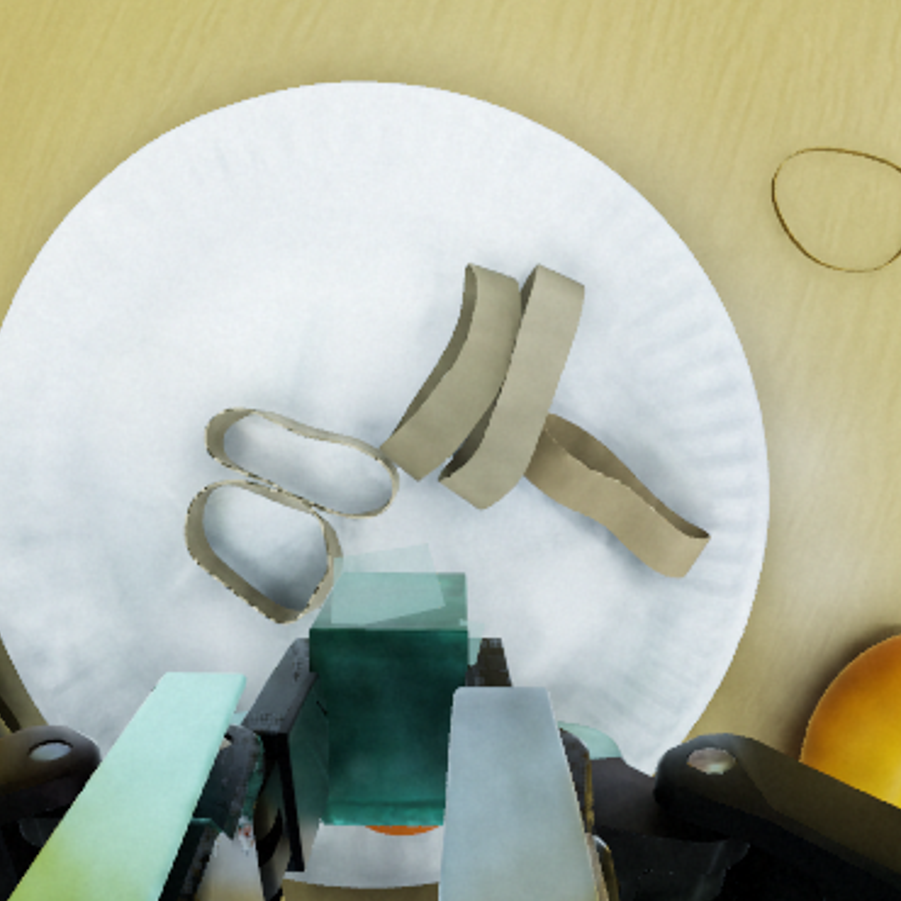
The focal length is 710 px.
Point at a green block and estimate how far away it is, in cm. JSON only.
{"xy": [390, 607], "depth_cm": 10.3}
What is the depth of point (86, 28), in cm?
17.1
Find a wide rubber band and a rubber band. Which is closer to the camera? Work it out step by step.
Wide rubber band: pixel (476, 337), depth ≈ 16.3 cm
Rubber band: pixel (234, 580), depth ≈ 18.6 cm
Depths: 16.3 < 18.6
Answer: wide rubber band
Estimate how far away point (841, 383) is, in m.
0.191
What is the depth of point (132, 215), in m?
0.166
